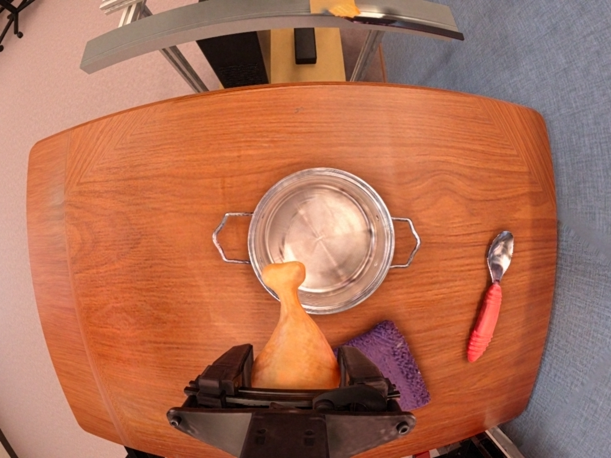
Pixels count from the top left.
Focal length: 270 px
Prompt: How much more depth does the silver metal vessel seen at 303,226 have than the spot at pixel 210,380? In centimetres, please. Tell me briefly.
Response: My estimate is 10.8 cm.

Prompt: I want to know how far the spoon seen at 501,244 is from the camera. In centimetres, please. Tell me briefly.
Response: Somewhere near 20.8 cm.

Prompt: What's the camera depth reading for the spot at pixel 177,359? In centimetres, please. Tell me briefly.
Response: The spot at pixel 177,359 sits about 21.1 cm away.

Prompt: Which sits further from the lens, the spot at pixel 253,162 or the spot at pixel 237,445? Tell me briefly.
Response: The spot at pixel 253,162, it's more distant.

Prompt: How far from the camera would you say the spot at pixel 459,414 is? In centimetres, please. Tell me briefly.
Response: I'd say 21.7 cm.

